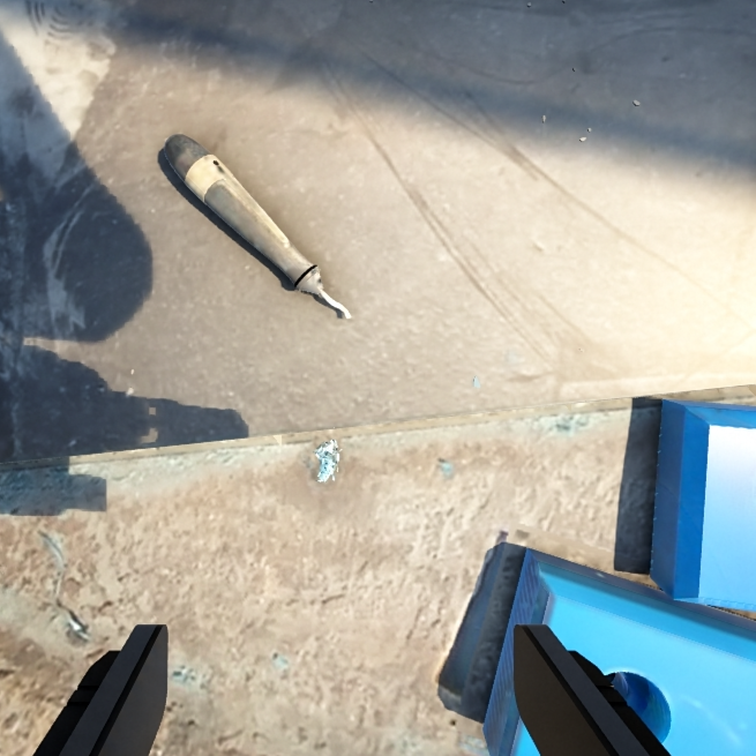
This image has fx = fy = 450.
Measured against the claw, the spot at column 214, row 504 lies left.
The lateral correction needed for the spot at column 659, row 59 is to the right.
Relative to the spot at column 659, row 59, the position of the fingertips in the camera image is lower.
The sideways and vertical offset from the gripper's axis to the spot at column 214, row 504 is 76 mm left and 44 mm down.
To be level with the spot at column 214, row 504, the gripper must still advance 201 mm.
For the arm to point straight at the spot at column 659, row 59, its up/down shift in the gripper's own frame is 230 mm up.
